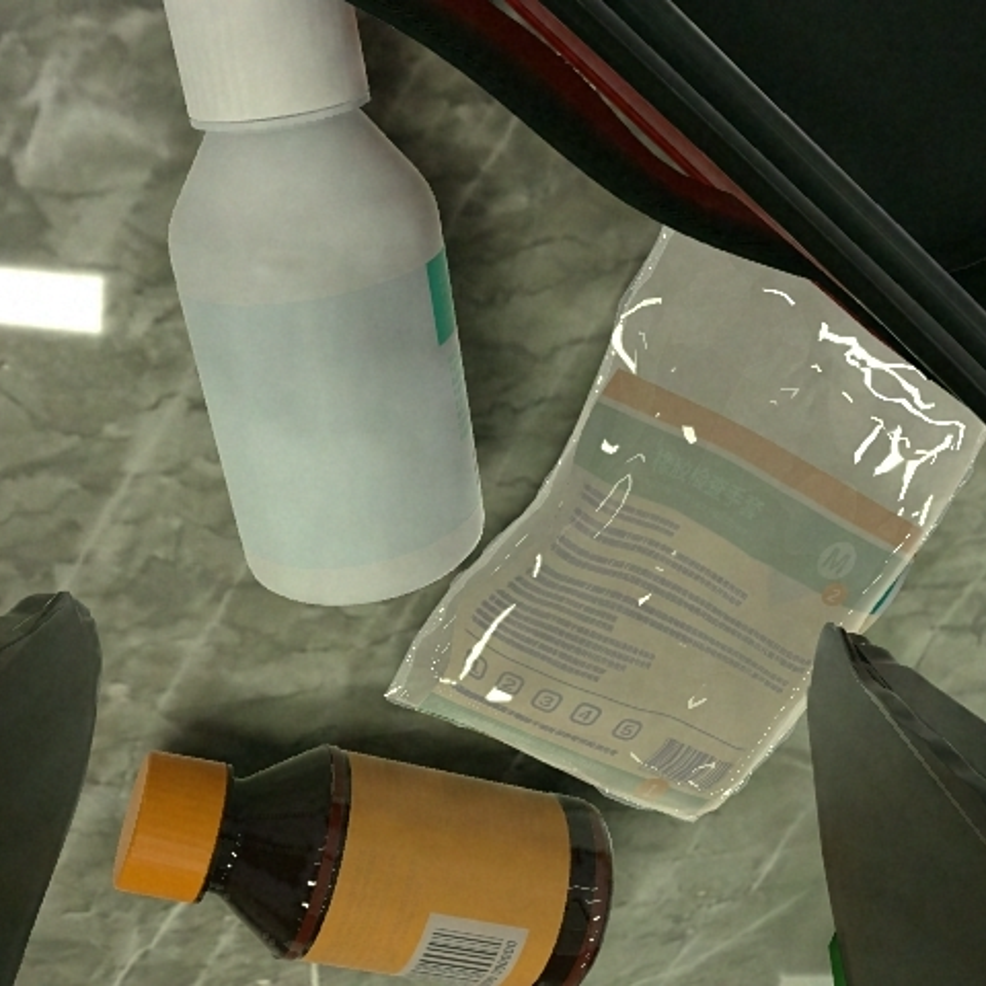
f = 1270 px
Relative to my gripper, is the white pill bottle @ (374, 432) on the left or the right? left
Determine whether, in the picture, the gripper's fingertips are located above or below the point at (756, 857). above
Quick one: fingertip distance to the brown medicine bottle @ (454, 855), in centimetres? 13.9
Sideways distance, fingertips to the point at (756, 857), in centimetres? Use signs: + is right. +6.2
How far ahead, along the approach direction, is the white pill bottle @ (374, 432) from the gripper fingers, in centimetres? 5.8
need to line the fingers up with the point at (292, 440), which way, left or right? left
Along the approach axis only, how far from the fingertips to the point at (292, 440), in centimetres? 5.6
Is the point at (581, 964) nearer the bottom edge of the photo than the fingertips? yes
